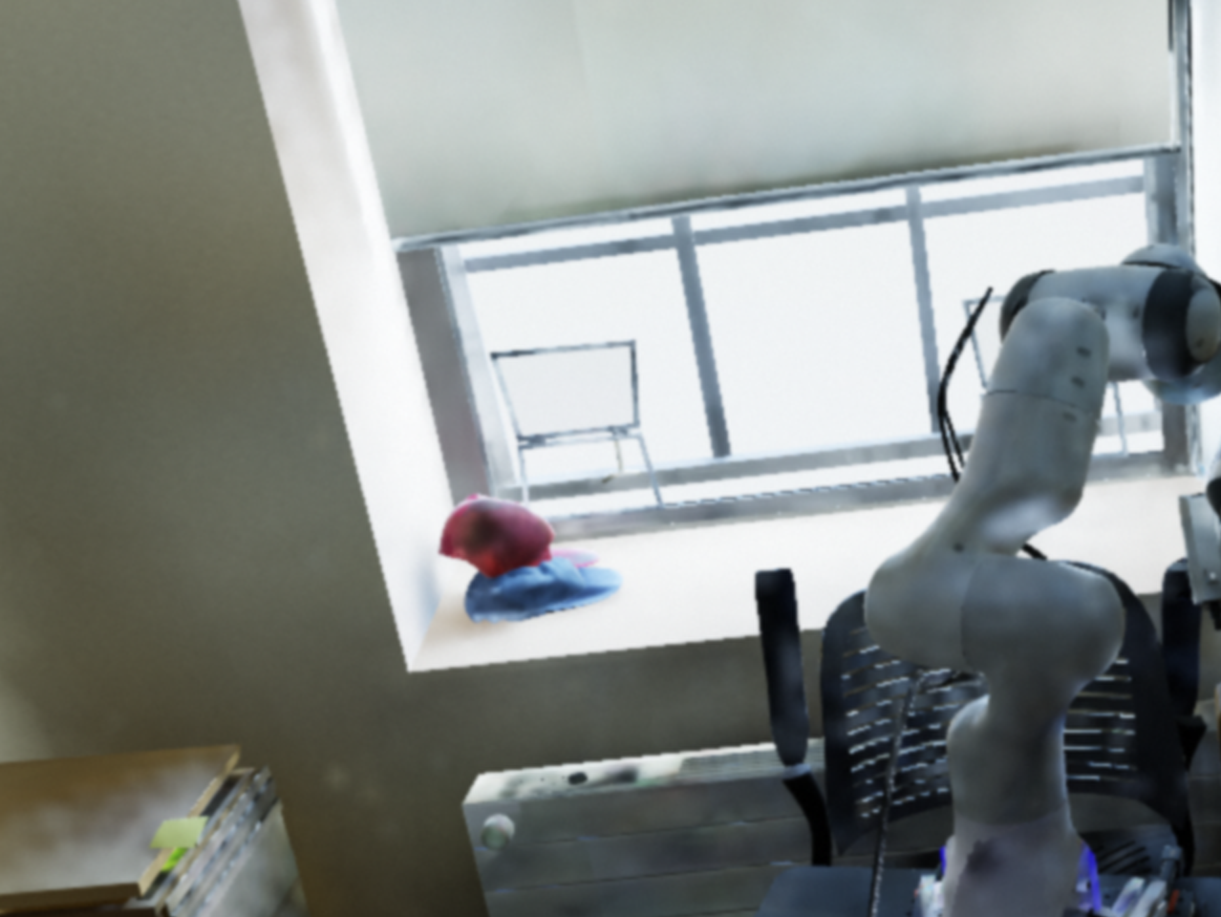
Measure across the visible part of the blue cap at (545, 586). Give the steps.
Physical size ≈ 25.2 cm
Edge pixels: (463, 603), (618, 572)
Apparent size = √((618 - 463)² + (603 - 572)²) = 158 px
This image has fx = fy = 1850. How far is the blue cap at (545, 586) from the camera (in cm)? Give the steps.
Depth = focal length × physical size / apparent size = 1850 × 25.2 / 158 = 295.1 cm
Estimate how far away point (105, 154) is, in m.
2.46
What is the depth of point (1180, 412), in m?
3.04
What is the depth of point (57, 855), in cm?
247.8
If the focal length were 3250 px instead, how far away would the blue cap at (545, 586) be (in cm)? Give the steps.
Depth = focal length × physical size / apparent size = 3250 × 25.2 / 158 = 518.4 cm
